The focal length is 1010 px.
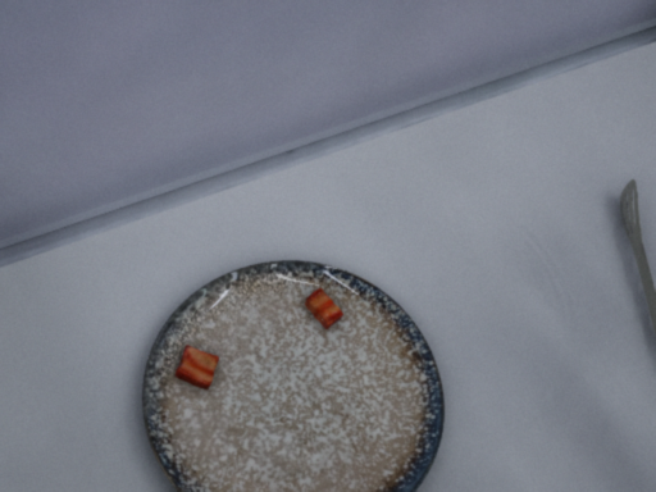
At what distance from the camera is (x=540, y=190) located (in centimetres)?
110.8

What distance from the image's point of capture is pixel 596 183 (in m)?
1.123

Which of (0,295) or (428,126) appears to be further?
(428,126)

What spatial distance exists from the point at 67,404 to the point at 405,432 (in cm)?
30.7

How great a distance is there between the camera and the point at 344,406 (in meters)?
0.927

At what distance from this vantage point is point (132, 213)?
1039mm

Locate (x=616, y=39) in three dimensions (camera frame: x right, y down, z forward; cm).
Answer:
(36.3, -26.0, 126.7)

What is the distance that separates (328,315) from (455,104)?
349 millimetres

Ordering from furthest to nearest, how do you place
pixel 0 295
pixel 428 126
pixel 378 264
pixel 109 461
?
pixel 428 126 > pixel 378 264 > pixel 0 295 > pixel 109 461

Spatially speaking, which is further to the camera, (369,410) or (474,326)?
(474,326)

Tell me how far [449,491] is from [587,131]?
47.3 centimetres

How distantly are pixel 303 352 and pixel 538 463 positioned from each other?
9.52 inches

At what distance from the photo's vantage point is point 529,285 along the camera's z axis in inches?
40.96

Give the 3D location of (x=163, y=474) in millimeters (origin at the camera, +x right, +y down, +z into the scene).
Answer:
(-144, 201, 886)

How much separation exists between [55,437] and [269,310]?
228mm

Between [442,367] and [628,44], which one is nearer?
[442,367]

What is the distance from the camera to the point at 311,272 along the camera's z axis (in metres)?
0.989

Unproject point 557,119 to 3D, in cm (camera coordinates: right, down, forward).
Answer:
(26.6, -14.6, 116.6)

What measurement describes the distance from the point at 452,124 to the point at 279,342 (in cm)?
35.0

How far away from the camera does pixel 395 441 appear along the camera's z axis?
0.916 metres

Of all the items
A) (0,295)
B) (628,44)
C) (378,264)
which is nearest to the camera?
(0,295)

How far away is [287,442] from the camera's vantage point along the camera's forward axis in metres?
0.902

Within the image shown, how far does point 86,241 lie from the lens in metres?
1.000
